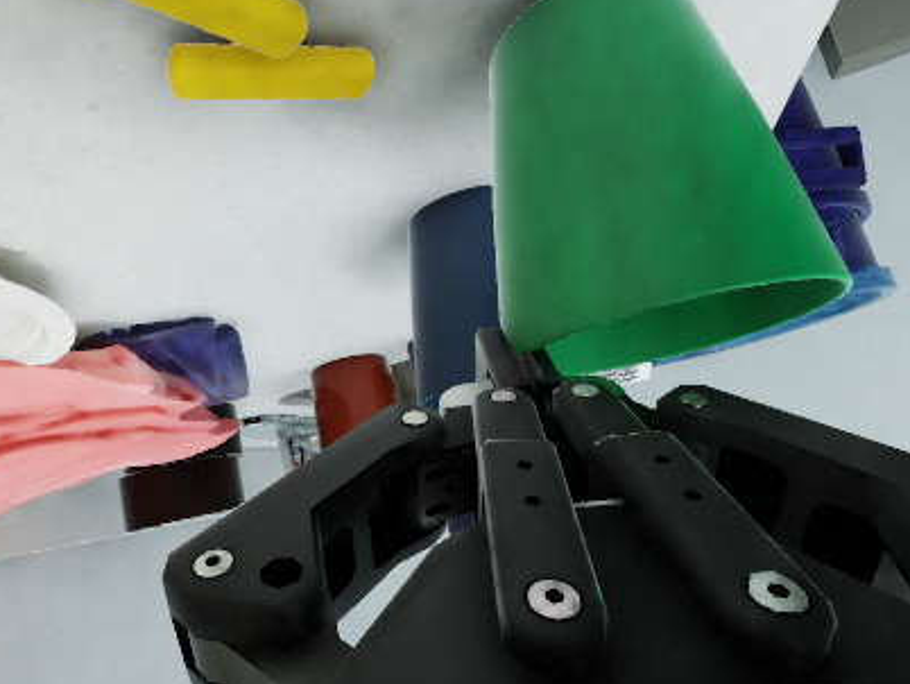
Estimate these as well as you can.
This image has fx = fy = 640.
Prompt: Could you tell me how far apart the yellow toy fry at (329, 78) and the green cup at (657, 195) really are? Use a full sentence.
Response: The straight-line distance between the yellow toy fry at (329, 78) and the green cup at (657, 195) is 3.4 in.

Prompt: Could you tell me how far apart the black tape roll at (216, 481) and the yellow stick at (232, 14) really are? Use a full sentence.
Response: The straight-line distance between the black tape roll at (216, 481) and the yellow stick at (232, 14) is 19.0 in.

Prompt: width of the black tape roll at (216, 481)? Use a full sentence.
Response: To grasp the black tape roll at (216, 481), the gripper must open about 2.0 in.

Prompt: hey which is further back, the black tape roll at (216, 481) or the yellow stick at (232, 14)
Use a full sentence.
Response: For the black tape roll at (216, 481) versus the yellow stick at (232, 14), the deeper object is the black tape roll.

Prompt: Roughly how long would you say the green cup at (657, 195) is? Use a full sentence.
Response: Measured along its longest side, the green cup at (657, 195) is about 4.1 in.

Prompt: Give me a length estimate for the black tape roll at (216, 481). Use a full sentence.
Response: In the real world, the longest dimension of the black tape roll at (216, 481) is about 4.3 in.

